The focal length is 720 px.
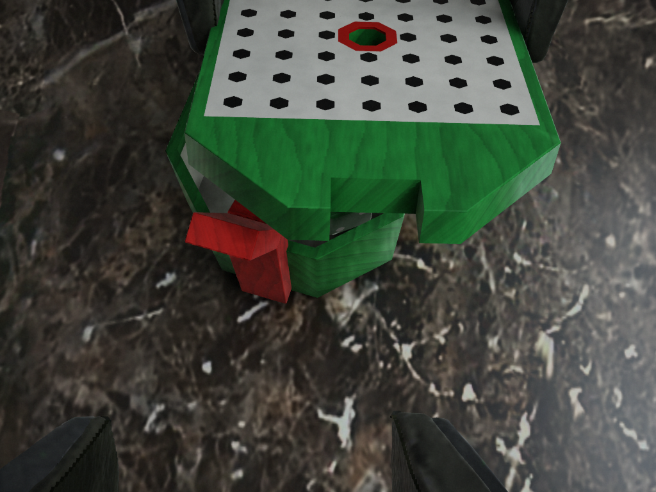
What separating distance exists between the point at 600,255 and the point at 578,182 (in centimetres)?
2.5

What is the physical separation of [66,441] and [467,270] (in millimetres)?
150

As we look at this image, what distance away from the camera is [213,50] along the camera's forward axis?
0.506ft

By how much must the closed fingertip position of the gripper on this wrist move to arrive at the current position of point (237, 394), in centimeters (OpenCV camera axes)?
(-1.6, 1.4, 10.2)

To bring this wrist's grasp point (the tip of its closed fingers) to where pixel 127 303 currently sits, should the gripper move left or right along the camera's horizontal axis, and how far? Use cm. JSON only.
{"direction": "left", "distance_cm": 5.0}

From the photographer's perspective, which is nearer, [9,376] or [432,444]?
[432,444]

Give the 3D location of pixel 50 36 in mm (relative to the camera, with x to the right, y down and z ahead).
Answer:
(-95, -72, 248)

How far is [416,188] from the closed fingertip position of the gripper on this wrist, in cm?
5.2

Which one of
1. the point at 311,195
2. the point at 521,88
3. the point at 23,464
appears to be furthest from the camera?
the point at 521,88

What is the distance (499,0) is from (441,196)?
7.6 cm

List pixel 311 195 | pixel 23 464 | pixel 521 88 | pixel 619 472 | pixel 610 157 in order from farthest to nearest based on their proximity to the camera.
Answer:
pixel 610 157 → pixel 619 472 → pixel 521 88 → pixel 311 195 → pixel 23 464

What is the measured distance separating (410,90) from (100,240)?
0.391 feet

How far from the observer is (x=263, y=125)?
0.446 ft

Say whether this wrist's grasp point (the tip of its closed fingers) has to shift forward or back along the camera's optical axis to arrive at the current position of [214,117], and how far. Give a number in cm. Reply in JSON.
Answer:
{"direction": "forward", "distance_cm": 3.4}

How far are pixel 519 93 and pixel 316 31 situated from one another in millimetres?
47

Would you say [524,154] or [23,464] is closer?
[23,464]

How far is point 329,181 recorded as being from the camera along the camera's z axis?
12.5cm

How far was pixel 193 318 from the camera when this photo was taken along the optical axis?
0.213 metres

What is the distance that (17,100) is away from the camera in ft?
0.785

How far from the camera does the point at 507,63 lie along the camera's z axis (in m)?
0.154

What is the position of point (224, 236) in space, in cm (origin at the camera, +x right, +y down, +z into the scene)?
(-2.1, -0.2, 14.4)

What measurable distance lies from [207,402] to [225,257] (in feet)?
0.135

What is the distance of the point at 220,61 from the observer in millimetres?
151

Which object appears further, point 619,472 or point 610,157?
point 610,157

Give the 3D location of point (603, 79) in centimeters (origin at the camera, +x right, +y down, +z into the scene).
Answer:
(9.3, -5.6, 24.3)

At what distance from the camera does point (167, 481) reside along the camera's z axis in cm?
19.7

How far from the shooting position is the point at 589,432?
20.2 centimetres
